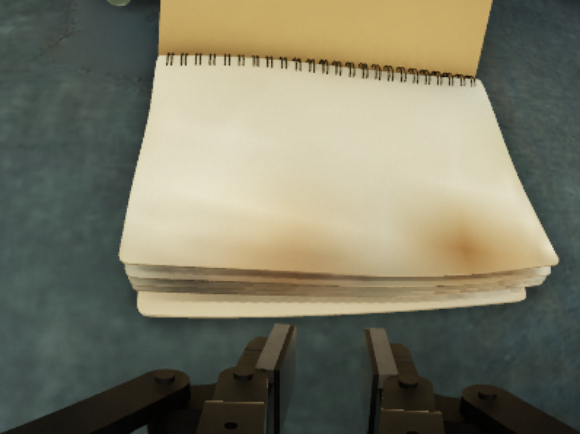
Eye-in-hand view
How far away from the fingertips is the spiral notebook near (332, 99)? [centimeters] 16.1 cm
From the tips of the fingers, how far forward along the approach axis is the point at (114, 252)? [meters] 0.073 m
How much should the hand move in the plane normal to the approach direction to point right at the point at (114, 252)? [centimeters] left 10.7 cm; up 1.8 cm
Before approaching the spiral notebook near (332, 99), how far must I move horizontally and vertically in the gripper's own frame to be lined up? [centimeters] left 0.1 cm; up 9.5 cm
